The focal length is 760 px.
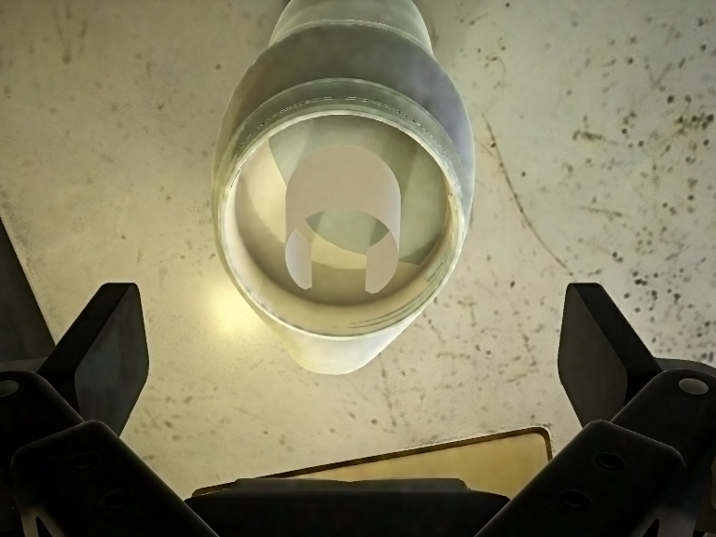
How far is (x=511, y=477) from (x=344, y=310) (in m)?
0.284

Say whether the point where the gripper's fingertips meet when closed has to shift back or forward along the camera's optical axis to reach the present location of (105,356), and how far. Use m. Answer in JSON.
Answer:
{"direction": "back", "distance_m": 0.036}

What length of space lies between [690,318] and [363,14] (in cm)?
27.5

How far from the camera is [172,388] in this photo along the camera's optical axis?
44.7 centimetres

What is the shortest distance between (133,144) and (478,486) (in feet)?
0.953

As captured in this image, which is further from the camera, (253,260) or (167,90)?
(167,90)

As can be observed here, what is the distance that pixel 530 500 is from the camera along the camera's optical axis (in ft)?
0.269

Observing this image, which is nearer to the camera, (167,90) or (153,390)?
(167,90)

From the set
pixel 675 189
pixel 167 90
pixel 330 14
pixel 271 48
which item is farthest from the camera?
pixel 675 189

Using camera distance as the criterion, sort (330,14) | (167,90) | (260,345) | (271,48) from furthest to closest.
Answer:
1. (260,345)
2. (167,90)
3. (330,14)
4. (271,48)

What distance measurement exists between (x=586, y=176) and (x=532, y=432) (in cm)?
16.2

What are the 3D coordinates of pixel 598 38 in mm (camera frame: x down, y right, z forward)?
(-113, 119, 374)

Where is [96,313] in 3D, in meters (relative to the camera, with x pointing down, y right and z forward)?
(0.008, -0.047, 0.137)

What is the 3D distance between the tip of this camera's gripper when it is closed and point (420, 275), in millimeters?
69

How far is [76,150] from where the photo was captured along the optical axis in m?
0.389

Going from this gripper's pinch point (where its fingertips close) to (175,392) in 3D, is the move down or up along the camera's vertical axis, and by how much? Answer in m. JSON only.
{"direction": "down", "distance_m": 0.067}

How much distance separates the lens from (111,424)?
135 mm

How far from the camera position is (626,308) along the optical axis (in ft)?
1.423

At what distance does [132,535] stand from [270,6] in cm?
32.6

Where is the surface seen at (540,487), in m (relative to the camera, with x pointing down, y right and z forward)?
(0.024, 0.020, 0.084)

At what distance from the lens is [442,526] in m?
0.088

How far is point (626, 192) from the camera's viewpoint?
406 mm

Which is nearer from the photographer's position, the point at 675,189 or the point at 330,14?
the point at 330,14

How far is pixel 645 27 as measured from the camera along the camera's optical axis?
372 mm

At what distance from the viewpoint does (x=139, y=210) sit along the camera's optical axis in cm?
40.3

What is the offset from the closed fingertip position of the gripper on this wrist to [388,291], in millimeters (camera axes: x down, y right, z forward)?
(1, 11, 69)

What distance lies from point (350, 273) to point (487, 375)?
0.235 meters
